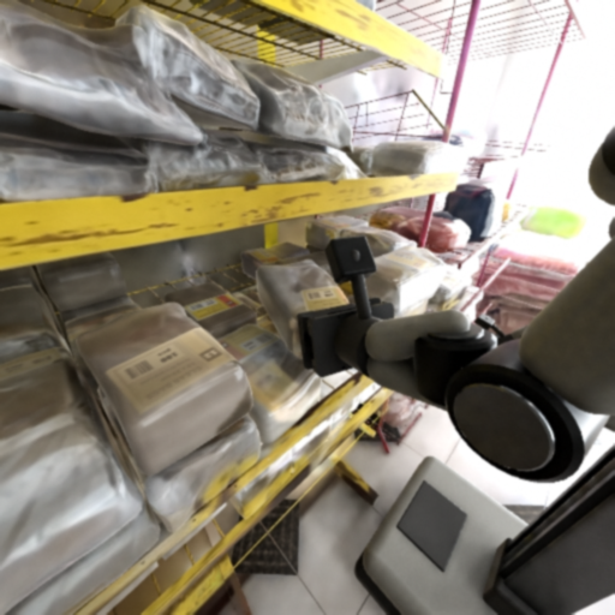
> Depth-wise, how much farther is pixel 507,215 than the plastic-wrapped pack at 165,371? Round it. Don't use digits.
Ninety-one centimetres.
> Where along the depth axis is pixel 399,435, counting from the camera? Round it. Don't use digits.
One hundred thirty-four centimetres.
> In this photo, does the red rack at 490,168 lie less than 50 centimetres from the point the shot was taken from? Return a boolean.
False
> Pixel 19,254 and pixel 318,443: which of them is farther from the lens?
Pixel 318,443.
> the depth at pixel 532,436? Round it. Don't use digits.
Thirteen centimetres.
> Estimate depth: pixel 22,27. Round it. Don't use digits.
Nineteen centimetres.
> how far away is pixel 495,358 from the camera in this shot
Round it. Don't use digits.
Fifteen centimetres.
